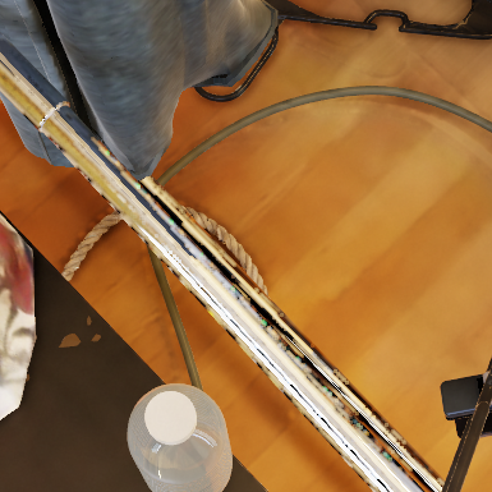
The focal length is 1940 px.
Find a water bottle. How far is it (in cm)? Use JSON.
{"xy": [188, 464], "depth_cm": 114.8}
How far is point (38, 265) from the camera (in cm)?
135.2
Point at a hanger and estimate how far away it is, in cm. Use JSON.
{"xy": [486, 18], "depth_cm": 186.8}
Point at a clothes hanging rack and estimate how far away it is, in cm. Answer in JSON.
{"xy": [352, 440], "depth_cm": 89.3}
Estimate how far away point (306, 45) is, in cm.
187.1
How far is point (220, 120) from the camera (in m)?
1.85
